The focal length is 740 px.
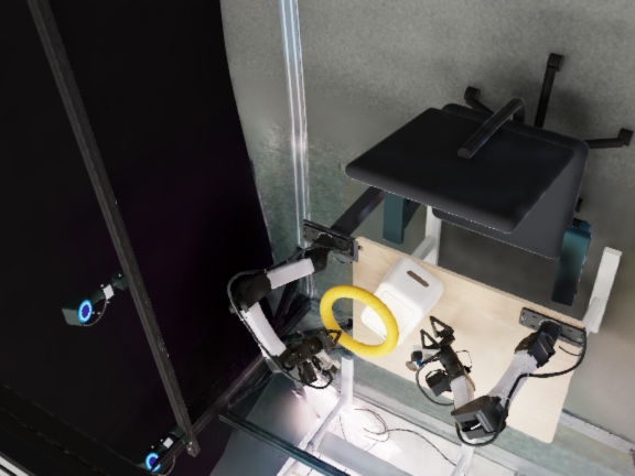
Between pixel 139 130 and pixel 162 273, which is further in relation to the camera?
pixel 162 273

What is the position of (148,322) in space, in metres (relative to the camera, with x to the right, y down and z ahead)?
(-0.632, 0.316, 2.800)

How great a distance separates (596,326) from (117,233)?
1.817 metres

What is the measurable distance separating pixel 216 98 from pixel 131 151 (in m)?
0.469

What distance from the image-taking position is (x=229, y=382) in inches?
134.04

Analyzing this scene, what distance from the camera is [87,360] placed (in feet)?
9.831

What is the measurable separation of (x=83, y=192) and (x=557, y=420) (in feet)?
6.153

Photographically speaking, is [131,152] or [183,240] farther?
[183,240]

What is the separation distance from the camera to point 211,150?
10.592ft

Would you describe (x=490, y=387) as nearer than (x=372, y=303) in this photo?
No

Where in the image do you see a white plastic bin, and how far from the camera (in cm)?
(407, 311), 231.3 cm

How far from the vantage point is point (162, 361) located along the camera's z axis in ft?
9.633

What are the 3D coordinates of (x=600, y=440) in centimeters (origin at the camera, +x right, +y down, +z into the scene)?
(124.2, 88.9, 319.5)

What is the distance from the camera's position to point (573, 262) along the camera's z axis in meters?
2.054

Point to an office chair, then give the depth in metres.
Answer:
(482, 166), 1.806 metres

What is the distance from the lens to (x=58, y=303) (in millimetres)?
2827

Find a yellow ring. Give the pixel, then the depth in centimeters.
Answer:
[346,291], 231.4 centimeters

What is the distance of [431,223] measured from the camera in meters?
3.005

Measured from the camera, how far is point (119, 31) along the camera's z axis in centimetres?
264.9

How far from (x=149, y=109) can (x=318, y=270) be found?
39.38 inches
